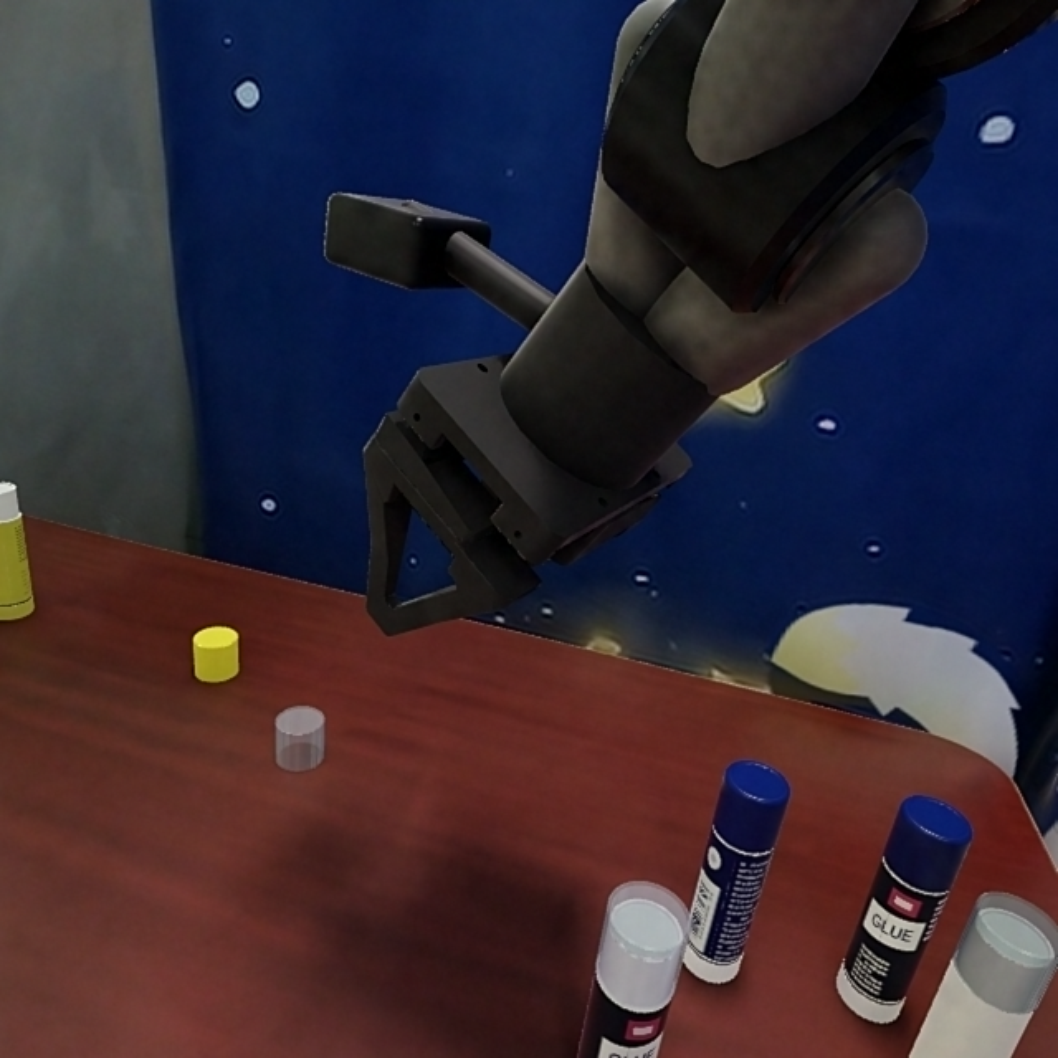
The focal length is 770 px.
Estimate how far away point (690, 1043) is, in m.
0.291
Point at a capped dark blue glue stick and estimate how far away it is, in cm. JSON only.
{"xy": [885, 913], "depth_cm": 29.3}
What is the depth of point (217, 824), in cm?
36.5
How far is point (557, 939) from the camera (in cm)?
32.7
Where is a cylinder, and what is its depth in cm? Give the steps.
Pixel: (296, 736)
Endpoints: (300, 706), (300, 772)
Size in pixels = 772 − 706 = 66 px
True size ≈ 3.4 cm
Distance from the camera = focal length × true size / size in pixels = 770 × 3.4 / 66 = 39.7 cm
